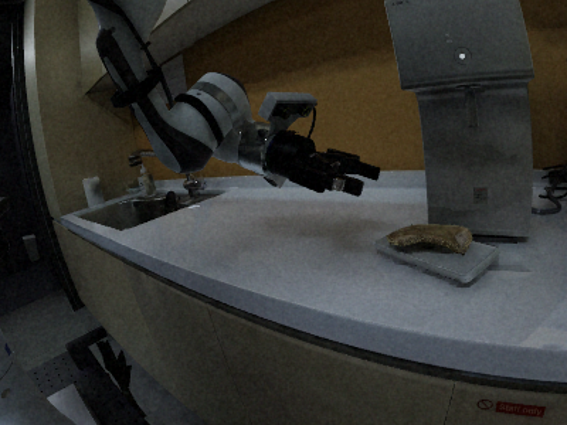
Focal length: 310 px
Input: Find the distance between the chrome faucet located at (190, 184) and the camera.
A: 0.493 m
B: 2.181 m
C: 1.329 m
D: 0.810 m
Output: C
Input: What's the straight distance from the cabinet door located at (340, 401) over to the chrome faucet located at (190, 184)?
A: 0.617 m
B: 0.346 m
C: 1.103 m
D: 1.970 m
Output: C
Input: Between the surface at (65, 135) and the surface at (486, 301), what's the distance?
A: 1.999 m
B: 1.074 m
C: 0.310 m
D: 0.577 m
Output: A
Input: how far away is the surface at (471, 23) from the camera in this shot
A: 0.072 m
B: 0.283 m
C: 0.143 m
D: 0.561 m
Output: B
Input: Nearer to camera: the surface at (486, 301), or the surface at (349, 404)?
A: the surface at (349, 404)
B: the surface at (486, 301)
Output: B
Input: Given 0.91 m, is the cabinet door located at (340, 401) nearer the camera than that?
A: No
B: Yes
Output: B
